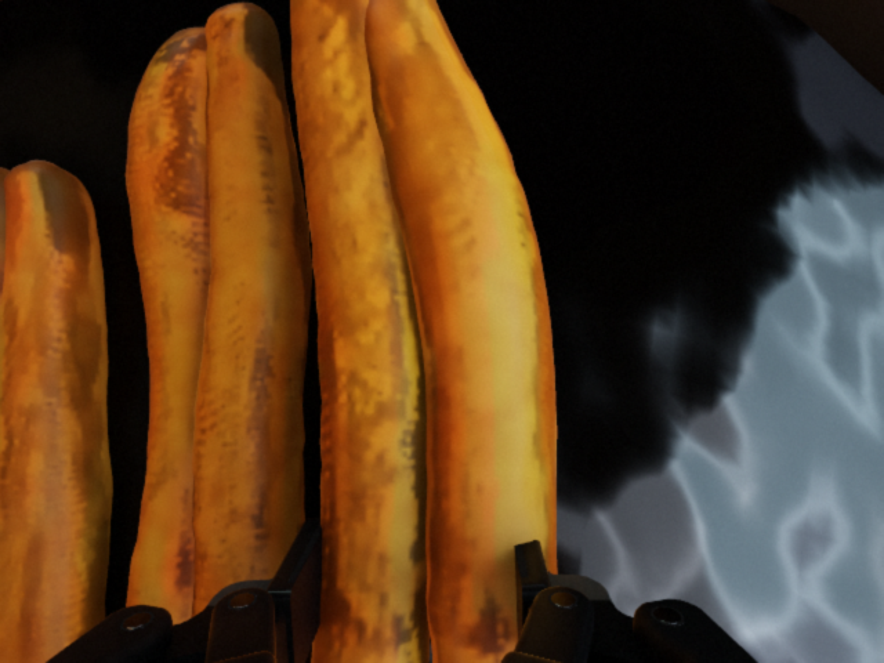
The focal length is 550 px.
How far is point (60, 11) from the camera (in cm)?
22.4
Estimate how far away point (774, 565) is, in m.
0.186
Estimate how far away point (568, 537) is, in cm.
19.0
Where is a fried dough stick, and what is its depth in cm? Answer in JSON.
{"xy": [224, 392], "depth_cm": 17.1}
